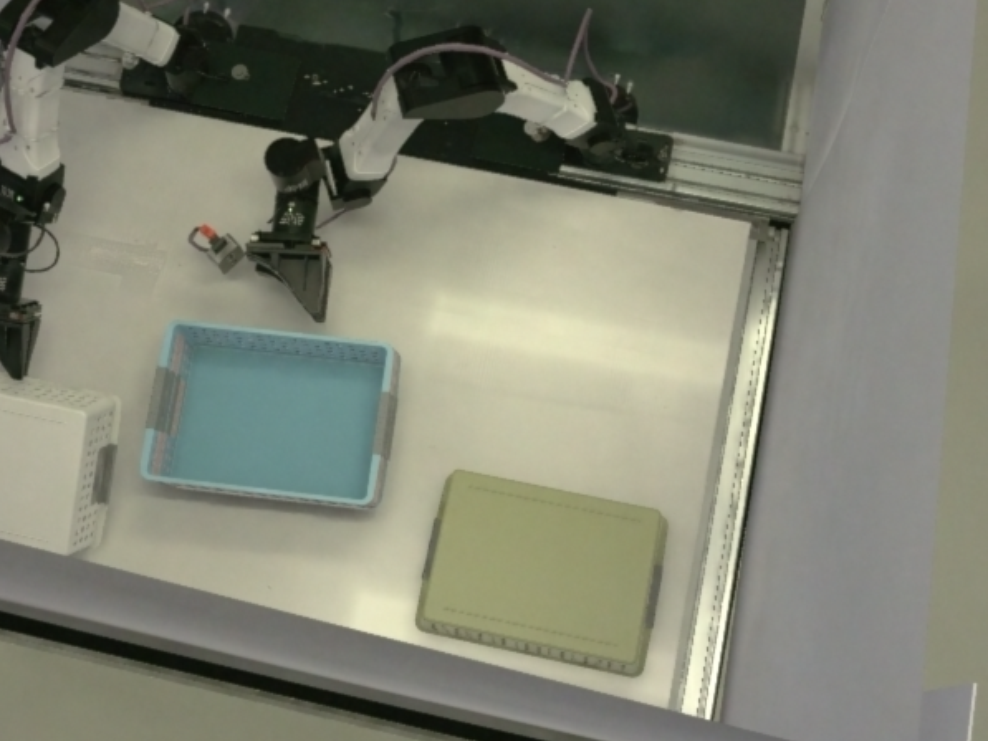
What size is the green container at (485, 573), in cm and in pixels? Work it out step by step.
True size ≈ 30.3 cm
Edges: (427, 549), (658, 596)
Size in pixels = √((658 − 427)² + (596 − 549)²) = 236 px
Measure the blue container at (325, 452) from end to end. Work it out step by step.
True size ≈ 30.3 cm
Edges: (150, 397), (386, 425)
Size in pixels = √((386 − 150)² + (425 − 397)²) = 238 px
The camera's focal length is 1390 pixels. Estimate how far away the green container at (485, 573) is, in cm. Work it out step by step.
Depth = focal length × true size ÷ size in pixels = 1390 × 30.3 ÷ 236 = 178.5 cm
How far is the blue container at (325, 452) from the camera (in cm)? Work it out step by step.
Depth = focal length × true size ÷ size in pixels = 1390 × 30.3 ÷ 238 = 177.0 cm
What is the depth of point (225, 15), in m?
2.06
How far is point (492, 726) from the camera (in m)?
1.75
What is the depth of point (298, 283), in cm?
177.0
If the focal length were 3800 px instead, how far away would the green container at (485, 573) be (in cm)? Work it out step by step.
Depth = focal length × true size ÷ size in pixels = 3800 × 30.3 ÷ 236 = 487.9 cm
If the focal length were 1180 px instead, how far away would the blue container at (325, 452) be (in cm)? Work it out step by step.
Depth = focal length × true size ÷ size in pixels = 1180 × 30.3 ÷ 238 = 150.2 cm
